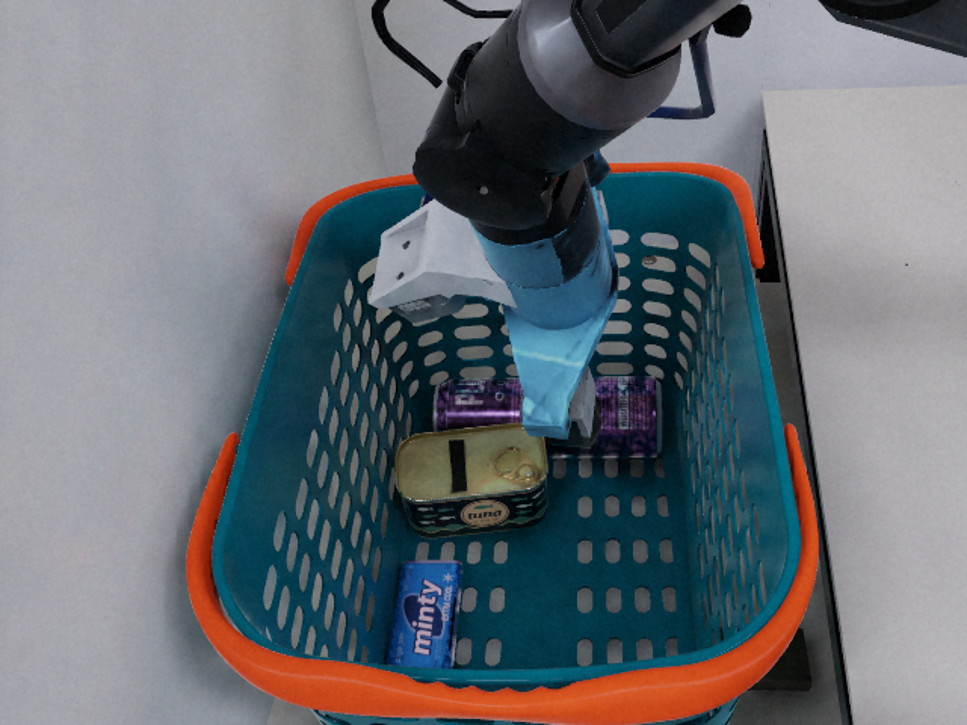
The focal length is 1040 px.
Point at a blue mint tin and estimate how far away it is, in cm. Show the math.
Pixel: (429, 582)
Edge pixels: (394, 609), (457, 616)
Size in pixels = √((457 - 394)² + (616 - 609)²) = 63 px
Physical size ≈ 4.0 cm
Distance from the camera = focal length · physical size / size in pixels = 1040 · 4.0 / 63 = 66.0 cm
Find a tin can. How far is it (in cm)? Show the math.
Pixel: (467, 470)
Edge pixels: (395, 489), (548, 472)
Size in pixels = √((548 - 395)² + (489 - 472)²) = 154 px
Physical size ≈ 10.0 cm
Distance from the camera = focal length · physical size / size in pixels = 1040 · 10.0 / 154 = 67.5 cm
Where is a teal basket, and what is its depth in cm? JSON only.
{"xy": [290, 410], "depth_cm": 55.1}
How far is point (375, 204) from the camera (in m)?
0.68
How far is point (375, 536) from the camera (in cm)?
65.1
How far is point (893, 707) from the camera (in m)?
0.43
